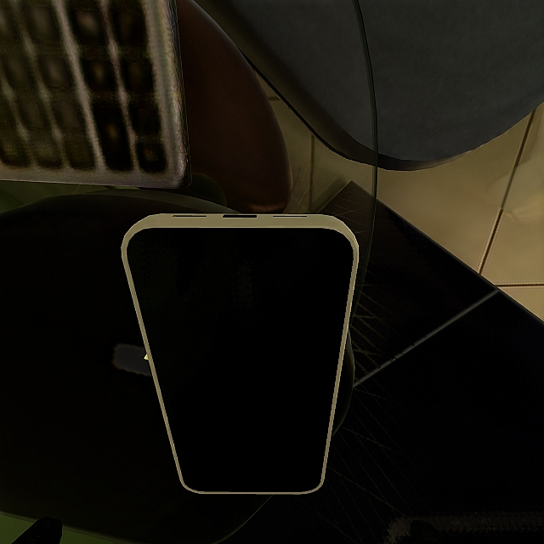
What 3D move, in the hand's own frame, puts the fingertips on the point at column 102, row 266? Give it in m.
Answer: Left: 0.06 m; up: 0.06 m; forward: 0.05 m.
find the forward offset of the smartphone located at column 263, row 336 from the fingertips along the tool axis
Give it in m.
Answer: Approx. 0.04 m.
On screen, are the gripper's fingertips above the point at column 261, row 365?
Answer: No.
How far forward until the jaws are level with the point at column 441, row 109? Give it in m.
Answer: Approx. 0.27 m.
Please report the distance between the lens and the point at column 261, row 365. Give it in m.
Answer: Approx. 0.12 m.
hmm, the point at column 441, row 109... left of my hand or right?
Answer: Right.
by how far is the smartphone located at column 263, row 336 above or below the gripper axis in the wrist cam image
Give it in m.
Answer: Up: 0.03 m.
